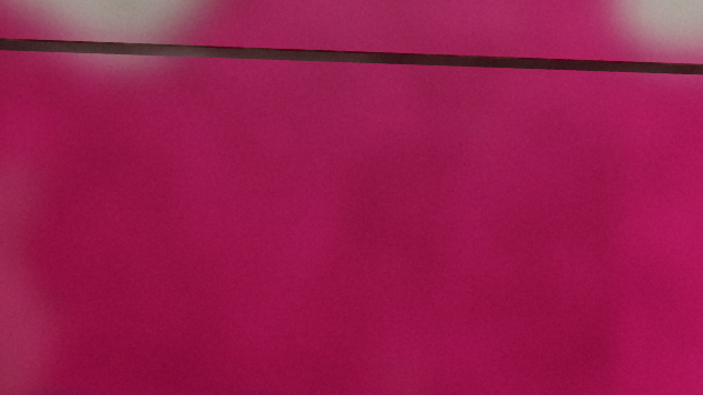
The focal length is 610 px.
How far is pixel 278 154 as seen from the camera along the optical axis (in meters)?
0.029

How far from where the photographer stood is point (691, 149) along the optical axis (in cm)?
3.0

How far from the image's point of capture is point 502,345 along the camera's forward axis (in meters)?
0.029

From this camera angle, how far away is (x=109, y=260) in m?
0.029

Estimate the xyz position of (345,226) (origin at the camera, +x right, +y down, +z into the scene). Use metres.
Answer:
(0.000, 0.001, 0.029)

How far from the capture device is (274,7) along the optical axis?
0.095 feet

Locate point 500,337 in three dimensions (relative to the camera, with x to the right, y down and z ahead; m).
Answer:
(0.007, 0.007, 0.029)

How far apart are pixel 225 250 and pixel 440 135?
0.038 feet

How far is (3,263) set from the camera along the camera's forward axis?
2.8 centimetres

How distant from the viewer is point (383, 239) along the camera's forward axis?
0.095 feet

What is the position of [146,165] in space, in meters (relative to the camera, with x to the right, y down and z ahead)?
(-0.010, -0.001, 0.029)

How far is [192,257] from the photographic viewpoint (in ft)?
0.094

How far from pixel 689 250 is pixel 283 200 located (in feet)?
0.065

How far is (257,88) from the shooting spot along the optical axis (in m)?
0.029

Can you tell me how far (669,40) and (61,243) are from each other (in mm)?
31

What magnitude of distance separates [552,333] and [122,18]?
0.025 meters

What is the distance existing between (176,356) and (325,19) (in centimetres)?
1.7
